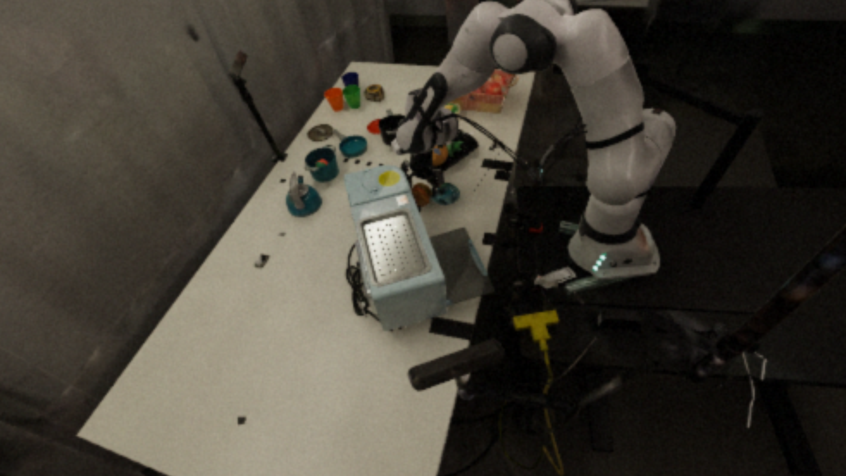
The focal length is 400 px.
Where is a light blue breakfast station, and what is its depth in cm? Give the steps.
Location: (448, 263)
Opposite edges: (374, 167), (437, 315)
Size in pixels = sqrt((437 - 374)^2 + (315 - 167)^2) = 161 px
True size: about 47.6 cm
Depth = focal length * true size / size in pixels = 400 * 47.6 / 161 = 118.3 cm
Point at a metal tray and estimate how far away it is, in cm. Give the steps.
Location: (381, 249)
Opposite edges: (363, 254), (420, 239)
Size in pixels = sqrt((420 - 363)^2 + (254 - 239)^2) = 59 px
True size: about 15.0 cm
Depth = focal length * true size / size in pixels = 400 * 15.0 / 59 = 101.7 cm
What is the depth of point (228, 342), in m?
1.147
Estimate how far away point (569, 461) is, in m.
1.528
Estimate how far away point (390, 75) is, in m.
1.928
